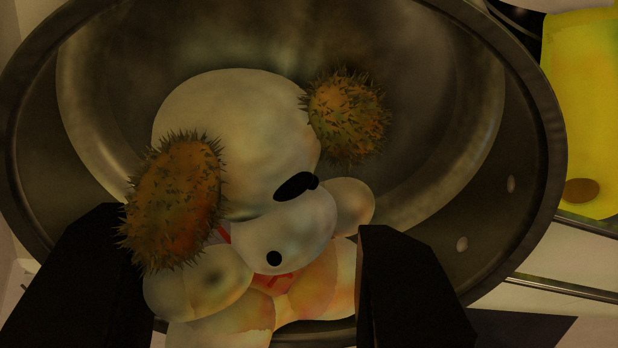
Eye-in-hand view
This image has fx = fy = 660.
What's the lateral misalignment of pixel (463, 43) relative to the jaws (cm)?
right 4.0
If the gripper were to line up with pixel (606, 156), would it shift left or right?
right
What is the fingertip distance to pixel (433, 192) (cm)? Just the number.
4.9
If we only count the gripper's forward direction, how far is pixel (606, 156) from the fingertips (cm)? Just the number.
1.7
